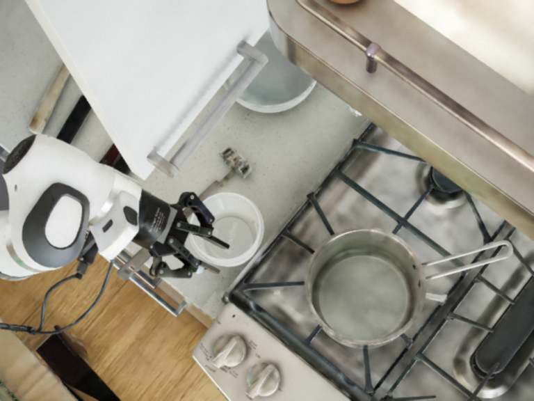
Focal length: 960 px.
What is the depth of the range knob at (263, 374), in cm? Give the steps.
Actual size ≈ 5.2 cm
Edge pixels: (261, 396), (265, 362)
Apparent size = √((265 − 261)² + (396 − 362)²) = 34 px
Depth = focal length × actual size / apparent size = 960 × 5.2 / 34 = 146.8 cm
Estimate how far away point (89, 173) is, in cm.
130.1
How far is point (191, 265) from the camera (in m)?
1.43
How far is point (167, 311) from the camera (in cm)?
244.9
